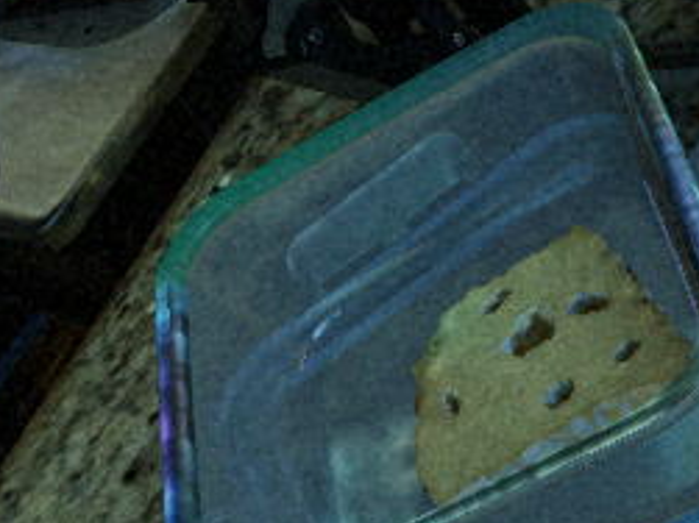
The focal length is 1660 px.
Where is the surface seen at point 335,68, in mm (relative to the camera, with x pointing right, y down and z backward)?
(-4, -59, -504)

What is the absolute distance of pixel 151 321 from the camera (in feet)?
2.051

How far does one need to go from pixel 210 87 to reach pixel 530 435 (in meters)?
0.575

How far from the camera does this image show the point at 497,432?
1.508ft

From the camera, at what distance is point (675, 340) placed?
0.444 metres

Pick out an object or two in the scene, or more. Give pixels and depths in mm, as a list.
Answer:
- clear glass food container [285, 440]: 506 mm

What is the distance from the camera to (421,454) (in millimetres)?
470

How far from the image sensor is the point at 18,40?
0.994 metres

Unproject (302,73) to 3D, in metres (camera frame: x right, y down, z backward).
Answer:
(-0.015, -0.058, -0.511)

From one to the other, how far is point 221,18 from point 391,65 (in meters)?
0.409

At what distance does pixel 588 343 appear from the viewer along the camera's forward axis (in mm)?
460

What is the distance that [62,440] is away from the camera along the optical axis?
0.612 metres

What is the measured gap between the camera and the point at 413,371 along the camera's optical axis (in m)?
0.492

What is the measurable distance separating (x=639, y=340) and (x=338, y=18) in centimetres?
13.6
